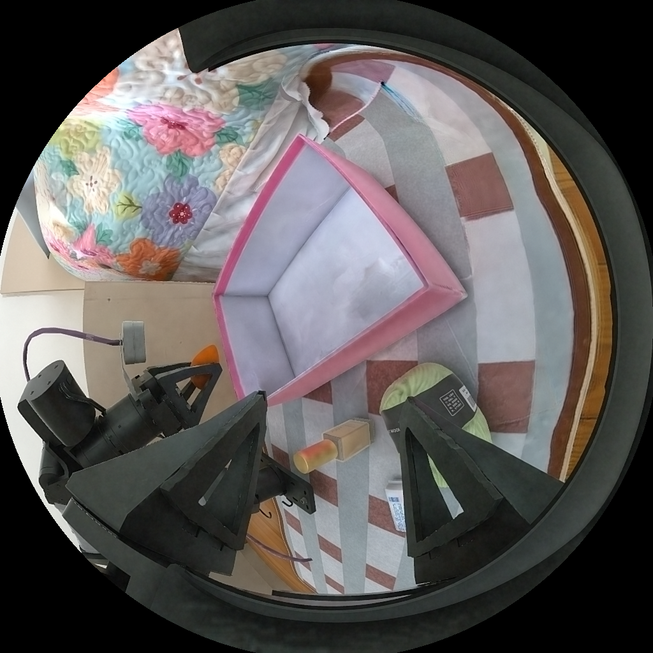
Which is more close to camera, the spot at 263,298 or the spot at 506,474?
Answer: The spot at 506,474.
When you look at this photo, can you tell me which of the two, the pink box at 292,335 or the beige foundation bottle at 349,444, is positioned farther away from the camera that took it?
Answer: The pink box.
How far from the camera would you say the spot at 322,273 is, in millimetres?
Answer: 314 mm.
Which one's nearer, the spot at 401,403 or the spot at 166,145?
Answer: The spot at 401,403.
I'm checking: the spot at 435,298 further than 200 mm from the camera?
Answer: No.
